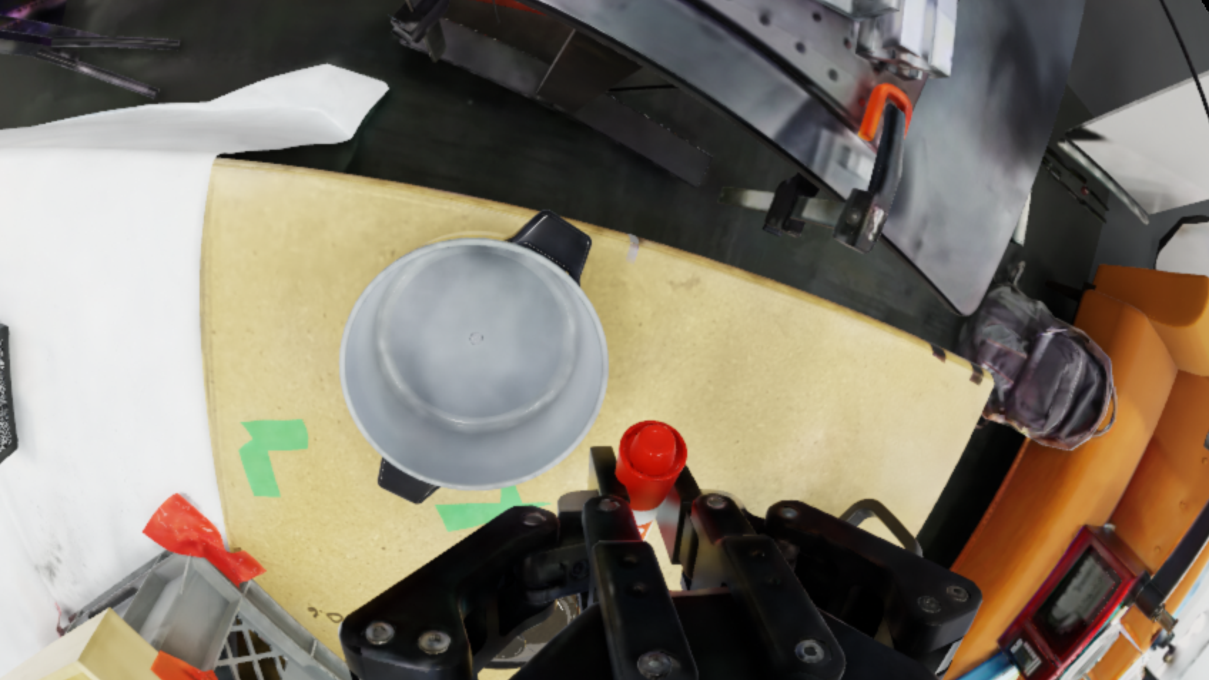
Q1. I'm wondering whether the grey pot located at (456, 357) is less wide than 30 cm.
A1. Yes.

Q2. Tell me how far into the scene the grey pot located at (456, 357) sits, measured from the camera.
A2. Approximately 29.3 cm.

